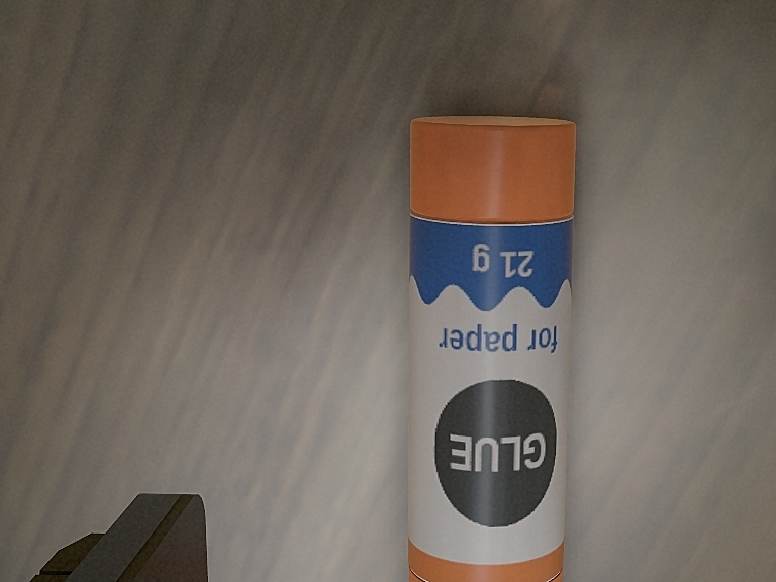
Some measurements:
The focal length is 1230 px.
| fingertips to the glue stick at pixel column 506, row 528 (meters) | 0.056 |
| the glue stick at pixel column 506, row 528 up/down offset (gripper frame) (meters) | down by 0.017 |
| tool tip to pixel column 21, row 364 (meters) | 0.123 |
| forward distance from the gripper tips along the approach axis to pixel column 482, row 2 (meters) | 0.081 |
